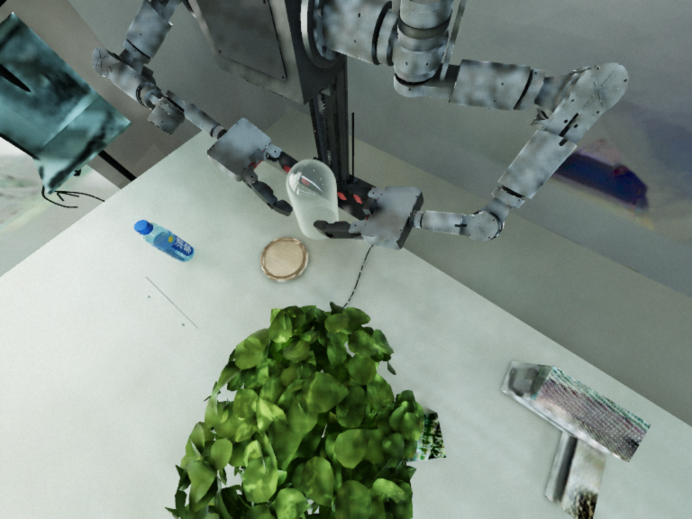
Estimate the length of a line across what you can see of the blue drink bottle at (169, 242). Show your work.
True size ≈ 16.8 cm
Edges: (151, 232), (193, 257)
Size in the image = √((193 - 151)² + (257 - 232)²) = 49 px
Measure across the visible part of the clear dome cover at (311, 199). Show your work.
True size ≈ 14.0 cm
Edges: (293, 206), (336, 191)
Size in the image = √((336 - 293)² + (206 - 191)²) = 46 px
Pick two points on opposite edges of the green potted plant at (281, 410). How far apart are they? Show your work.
True size ≈ 43.1 cm
Edges: (205, 410), (423, 410)
Size in the image = 423 - 205 = 218 px
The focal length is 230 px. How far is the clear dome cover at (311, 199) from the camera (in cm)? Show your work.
Distance = focal length × true size / size in the image = 230 × 14.0 / 46 = 70.0 cm
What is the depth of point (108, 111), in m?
1.047
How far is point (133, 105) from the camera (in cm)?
131.3
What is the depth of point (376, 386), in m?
0.451
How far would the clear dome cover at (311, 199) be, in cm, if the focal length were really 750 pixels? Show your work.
Distance = focal length × true size / size in the image = 750 × 14.0 / 46 = 228.3 cm
